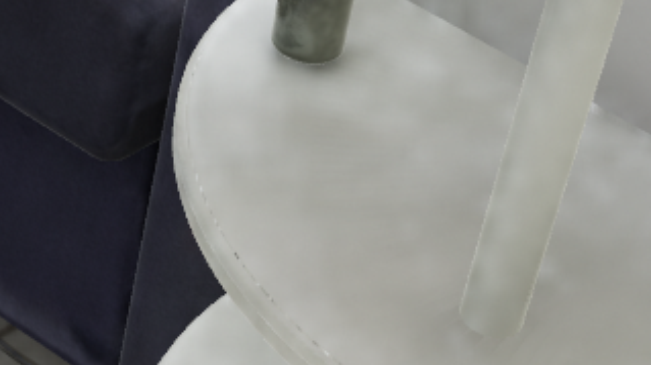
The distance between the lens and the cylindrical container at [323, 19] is 1011 mm.
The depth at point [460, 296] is 887 mm.
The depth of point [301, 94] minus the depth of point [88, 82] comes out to -437 mm.
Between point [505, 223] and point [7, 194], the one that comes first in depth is point [505, 223].
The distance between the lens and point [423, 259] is 905 mm.
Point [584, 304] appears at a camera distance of 898 mm.
